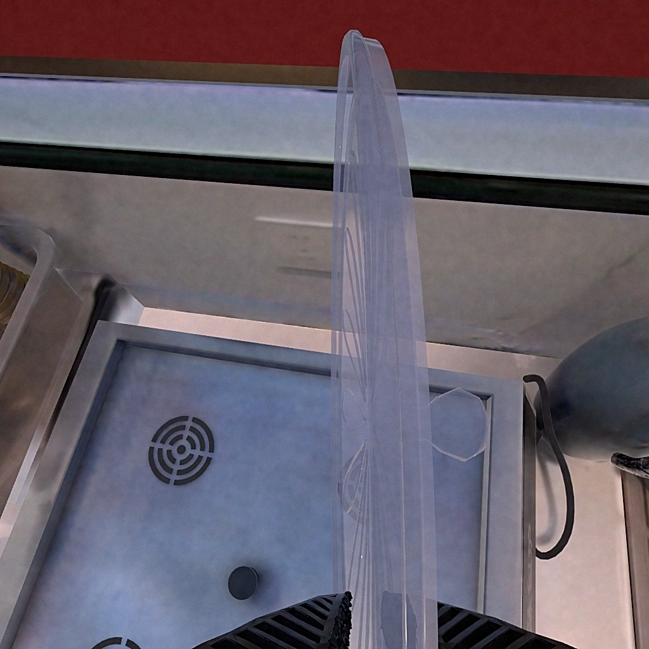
Comparing how far the black power cord seen at (568,478) and the clear lid seen at (390,331) are from the camera, the farther is the black power cord.
Of the spot at pixel (305,637) and the spot at pixel (14,614), the one in front from the camera's view is the spot at pixel (305,637).
Measured point to point, the clear lid seen at (390,331) and the spot at pixel (254,515) are 43 cm apart.
The image puts the spot at pixel (243,347) at a depth of 49 cm.
The distance from the camera to the spot at pixel (488,567) is 39 cm.
Measured from the camera, the spot at pixel (196,405) is 49 cm away.
The z-distance from the camera to the spot at pixel (254,515) is 44 cm.
